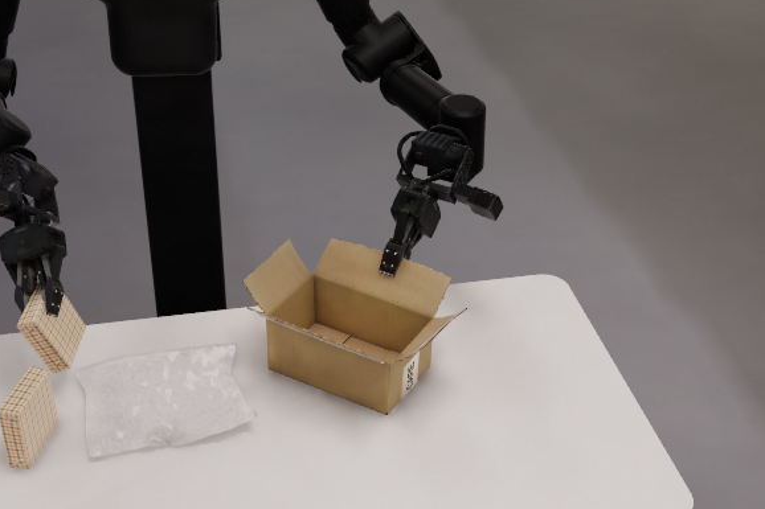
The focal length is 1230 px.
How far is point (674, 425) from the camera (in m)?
3.091
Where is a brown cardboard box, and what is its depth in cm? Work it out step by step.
Pixel: (331, 347)
Opposite edges: (245, 277), (431, 350)
Apparent size = √((431 - 245)² + (350 - 277)²) = 200 px
Actual size ≈ 30.5 cm
Distance = focal length × actual size / apparent size = 1230 × 30.5 / 200 = 187.6 cm
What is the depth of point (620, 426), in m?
1.850
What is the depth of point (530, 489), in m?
1.737
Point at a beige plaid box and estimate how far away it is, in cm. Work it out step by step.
Pixel: (32, 395)
Opposite edges: (20, 379), (36, 458)
Apparent size = √((36 - 20)² + (458 - 379)²) = 81 px
Actual size ≈ 11.7 cm
Distance = focal length × actual size / apparent size = 1230 × 11.7 / 81 = 177.7 cm
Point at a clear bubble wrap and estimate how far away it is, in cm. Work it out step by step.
Pixel: (121, 419)
Opposite edges: (84, 410), (239, 387)
Apparent size = √((239 - 84)² + (410 - 387)²) = 157 px
Actual size ≈ 23.1 cm
Distance = focal length × actual size / apparent size = 1230 × 23.1 / 157 = 181.0 cm
